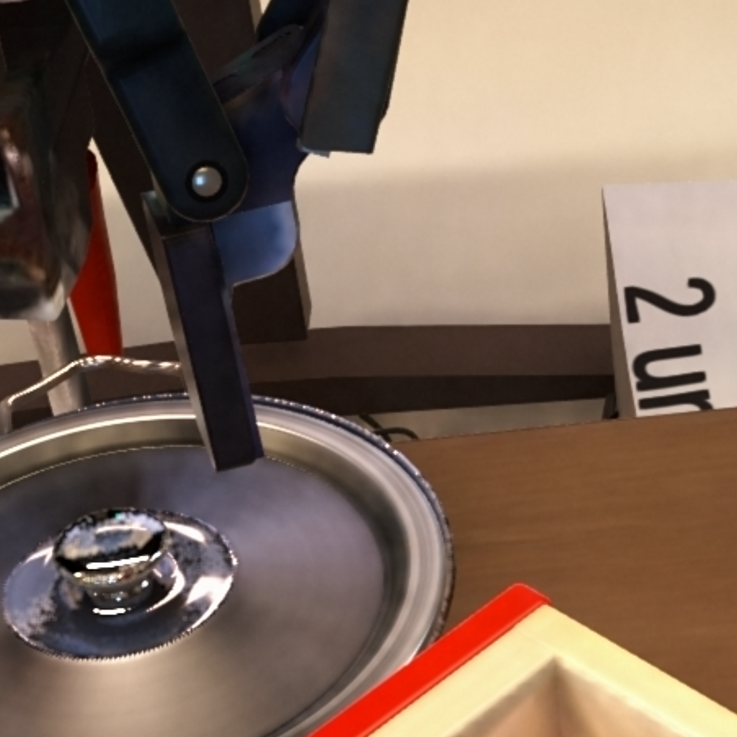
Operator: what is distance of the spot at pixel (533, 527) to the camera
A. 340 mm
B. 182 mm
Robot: A. 340 mm
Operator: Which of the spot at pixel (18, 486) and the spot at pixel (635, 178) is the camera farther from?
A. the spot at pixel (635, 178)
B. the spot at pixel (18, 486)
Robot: A. the spot at pixel (635, 178)
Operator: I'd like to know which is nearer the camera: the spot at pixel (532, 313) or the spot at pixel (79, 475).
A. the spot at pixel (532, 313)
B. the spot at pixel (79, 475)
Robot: B. the spot at pixel (79, 475)
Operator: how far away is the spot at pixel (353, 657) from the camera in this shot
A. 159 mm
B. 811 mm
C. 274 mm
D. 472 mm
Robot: C. 274 mm
